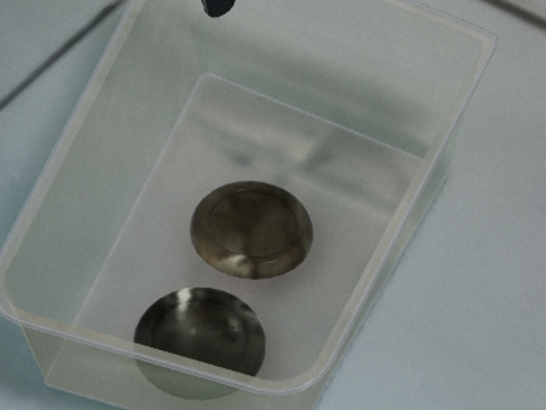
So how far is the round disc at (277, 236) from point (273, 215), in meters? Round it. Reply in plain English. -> My estimate is 0.01 m.
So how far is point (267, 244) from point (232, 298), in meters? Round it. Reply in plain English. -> My estimate is 0.03 m.
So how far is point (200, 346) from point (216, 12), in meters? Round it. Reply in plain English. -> My estimate is 0.15 m.
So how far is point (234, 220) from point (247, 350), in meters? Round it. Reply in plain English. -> My estimate is 0.06 m.
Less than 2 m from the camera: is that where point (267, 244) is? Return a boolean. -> true
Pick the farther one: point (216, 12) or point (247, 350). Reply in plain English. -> That would be point (247, 350).
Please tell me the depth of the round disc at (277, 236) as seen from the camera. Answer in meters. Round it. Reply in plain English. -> Maybe 0.80 m.
